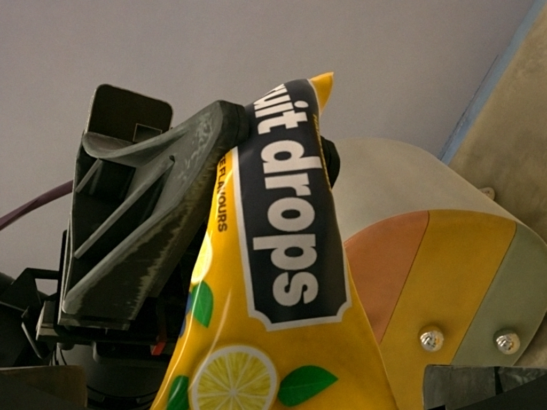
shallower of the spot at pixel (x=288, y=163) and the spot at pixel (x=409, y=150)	spot at pixel (x=288, y=163)
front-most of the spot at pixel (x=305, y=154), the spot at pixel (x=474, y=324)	spot at pixel (x=305, y=154)
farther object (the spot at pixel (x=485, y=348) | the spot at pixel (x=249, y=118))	spot at pixel (x=485, y=348)
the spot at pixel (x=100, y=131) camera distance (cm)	25.1
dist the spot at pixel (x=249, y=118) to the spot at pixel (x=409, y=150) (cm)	41.2
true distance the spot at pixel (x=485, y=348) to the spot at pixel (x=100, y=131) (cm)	38.8
